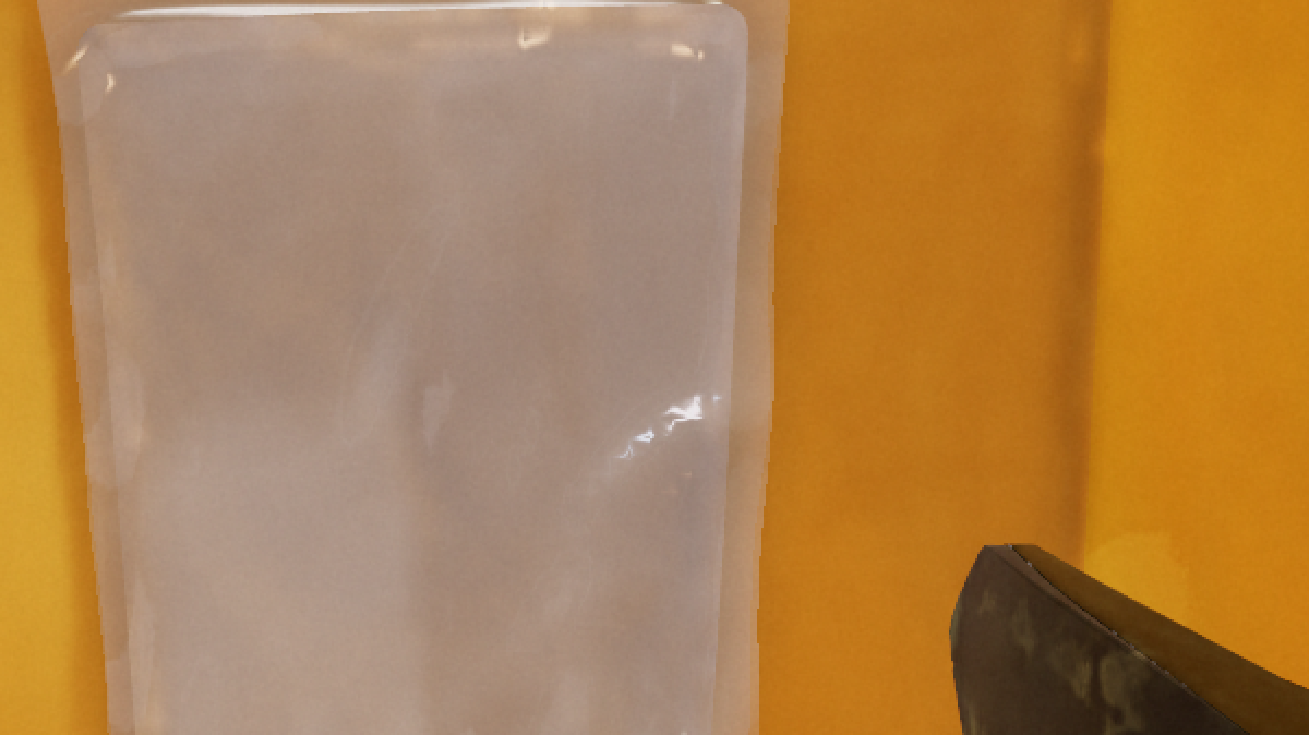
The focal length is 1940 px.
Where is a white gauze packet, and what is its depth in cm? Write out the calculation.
Pixel: (378, 363)
Endpoints: (85, 462), (769, 444)
Span in the image = √((769 − 85)² + (462 − 444)²) = 684 px
Actual span ≈ 7.2 cm
Depth = focal length × actual span / span in the image = 1940 × 7.2 / 684 = 20.4 cm
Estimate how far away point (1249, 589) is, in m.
0.174
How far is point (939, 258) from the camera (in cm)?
20.6
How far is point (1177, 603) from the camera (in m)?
0.190
